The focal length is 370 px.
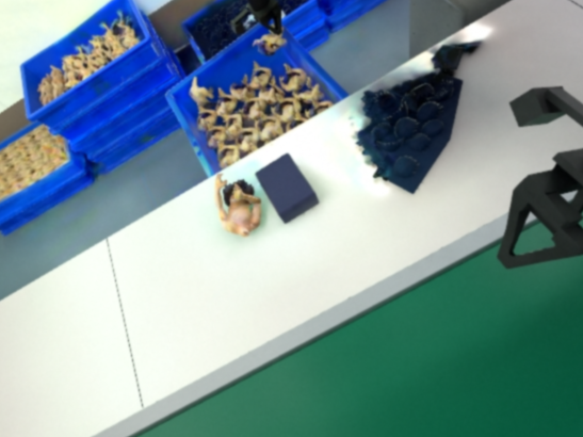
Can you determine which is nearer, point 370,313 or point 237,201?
point 370,313

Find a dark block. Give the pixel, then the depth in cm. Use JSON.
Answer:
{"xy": [285, 177], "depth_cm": 66.1}

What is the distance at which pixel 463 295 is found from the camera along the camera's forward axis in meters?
0.536

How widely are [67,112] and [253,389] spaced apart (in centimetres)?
165.4

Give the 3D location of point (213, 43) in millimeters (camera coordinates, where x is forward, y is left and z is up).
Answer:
(1963, 410, 918)

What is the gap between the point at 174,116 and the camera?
1.990m

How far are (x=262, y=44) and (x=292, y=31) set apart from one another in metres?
0.864

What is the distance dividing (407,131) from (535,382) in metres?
0.414

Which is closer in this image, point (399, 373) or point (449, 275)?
point (399, 373)

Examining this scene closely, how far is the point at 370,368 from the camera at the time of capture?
20.75 inches

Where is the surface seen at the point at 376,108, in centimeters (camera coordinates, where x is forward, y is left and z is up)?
(70.6, -15.9, 20.6)

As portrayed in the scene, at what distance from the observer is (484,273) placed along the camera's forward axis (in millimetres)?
541

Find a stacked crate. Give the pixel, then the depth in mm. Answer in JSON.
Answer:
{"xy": [99, 84], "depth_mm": 1646}

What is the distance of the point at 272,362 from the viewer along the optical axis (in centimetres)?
56.7

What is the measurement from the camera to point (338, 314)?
55.7 cm

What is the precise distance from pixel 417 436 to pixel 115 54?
6.135 ft

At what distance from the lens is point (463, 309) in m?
0.528

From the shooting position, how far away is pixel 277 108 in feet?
3.881

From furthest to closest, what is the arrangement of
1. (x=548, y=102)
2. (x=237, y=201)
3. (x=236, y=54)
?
1. (x=236, y=54)
2. (x=237, y=201)
3. (x=548, y=102)
